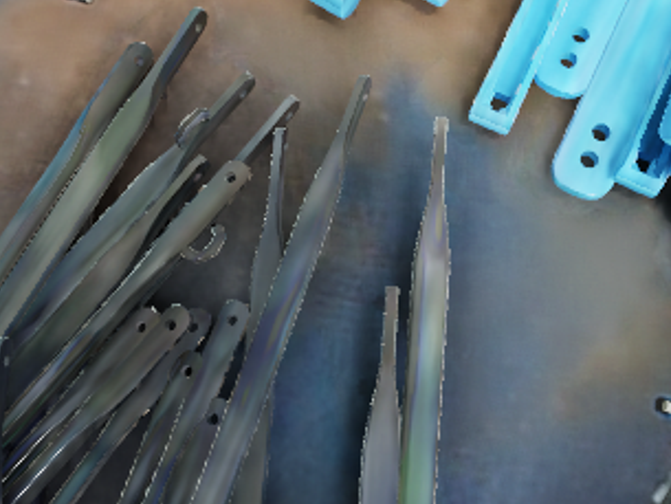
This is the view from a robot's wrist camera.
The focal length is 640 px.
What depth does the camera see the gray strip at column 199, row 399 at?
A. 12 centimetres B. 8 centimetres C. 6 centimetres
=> A. 12 centimetres
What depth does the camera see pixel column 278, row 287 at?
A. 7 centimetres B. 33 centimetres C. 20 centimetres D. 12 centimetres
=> D. 12 centimetres
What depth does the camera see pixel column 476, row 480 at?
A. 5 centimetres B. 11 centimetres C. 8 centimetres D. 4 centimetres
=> B. 11 centimetres
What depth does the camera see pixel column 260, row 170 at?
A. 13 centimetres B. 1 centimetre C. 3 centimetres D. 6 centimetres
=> A. 13 centimetres
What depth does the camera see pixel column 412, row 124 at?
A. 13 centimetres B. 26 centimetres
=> A. 13 centimetres
